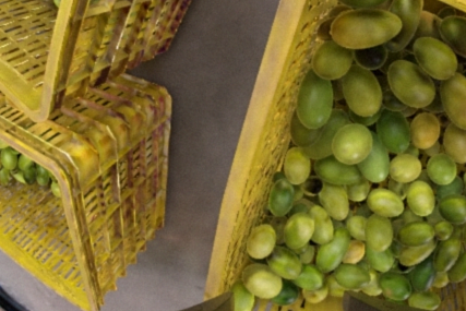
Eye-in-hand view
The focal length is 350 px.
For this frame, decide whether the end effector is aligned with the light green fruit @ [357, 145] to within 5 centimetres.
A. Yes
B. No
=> B.
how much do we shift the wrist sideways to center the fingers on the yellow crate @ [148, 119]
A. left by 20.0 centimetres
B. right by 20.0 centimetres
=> A.
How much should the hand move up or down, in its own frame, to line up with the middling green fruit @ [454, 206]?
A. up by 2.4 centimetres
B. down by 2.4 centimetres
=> B.
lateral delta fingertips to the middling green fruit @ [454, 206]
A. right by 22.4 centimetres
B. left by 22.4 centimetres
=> A.
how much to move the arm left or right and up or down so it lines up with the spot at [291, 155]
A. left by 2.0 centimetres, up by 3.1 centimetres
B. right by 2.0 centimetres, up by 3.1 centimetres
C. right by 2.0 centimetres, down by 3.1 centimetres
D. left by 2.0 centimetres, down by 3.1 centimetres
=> B.
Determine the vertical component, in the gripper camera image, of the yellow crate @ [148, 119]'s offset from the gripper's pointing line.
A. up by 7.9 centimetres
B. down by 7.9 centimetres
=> A.
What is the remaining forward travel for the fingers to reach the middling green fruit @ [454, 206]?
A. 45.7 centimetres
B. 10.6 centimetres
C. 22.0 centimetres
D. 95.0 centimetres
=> C.
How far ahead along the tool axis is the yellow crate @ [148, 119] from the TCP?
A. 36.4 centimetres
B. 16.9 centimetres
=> A.
